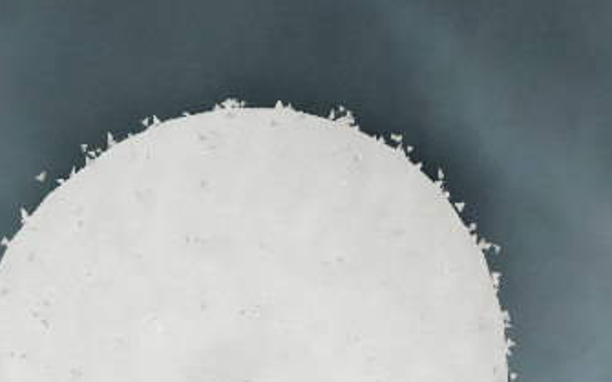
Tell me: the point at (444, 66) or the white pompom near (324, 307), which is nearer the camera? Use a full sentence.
The point at (444, 66) and the white pompom near (324, 307) differ in depth, and the closer of them is the white pompom near (324, 307).
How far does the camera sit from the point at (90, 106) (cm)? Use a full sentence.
From where the picture was taken, the point at (90, 106) is about 13.3 centimetres away.
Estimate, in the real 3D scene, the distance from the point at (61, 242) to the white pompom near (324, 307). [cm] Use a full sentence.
The distance from the point at (61, 242) to the white pompom near (324, 307) is 2.5 centimetres.
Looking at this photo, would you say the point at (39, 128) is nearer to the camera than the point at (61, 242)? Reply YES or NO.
NO
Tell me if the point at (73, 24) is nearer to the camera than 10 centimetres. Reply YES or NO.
NO
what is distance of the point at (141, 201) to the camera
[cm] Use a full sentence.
The camera is separated from the point at (141, 201) by 9.6 centimetres.
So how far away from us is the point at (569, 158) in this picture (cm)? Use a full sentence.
The z-distance from the camera to the point at (569, 158) is 13.3 centimetres.
